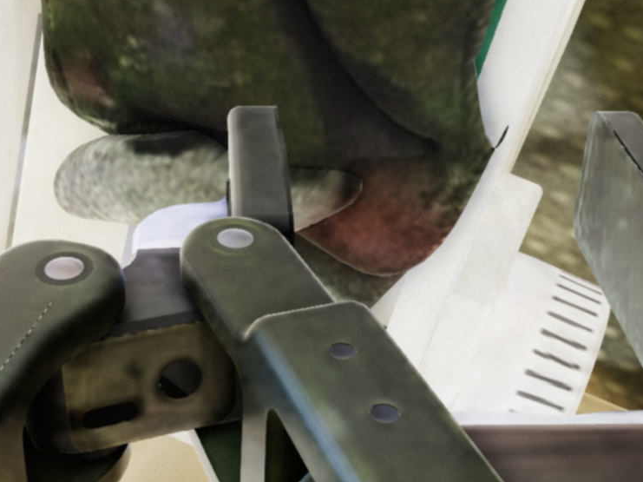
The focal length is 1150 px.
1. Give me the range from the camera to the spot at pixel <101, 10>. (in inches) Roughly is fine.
Its depth is about 10 inches.
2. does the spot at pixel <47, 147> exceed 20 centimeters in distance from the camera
yes
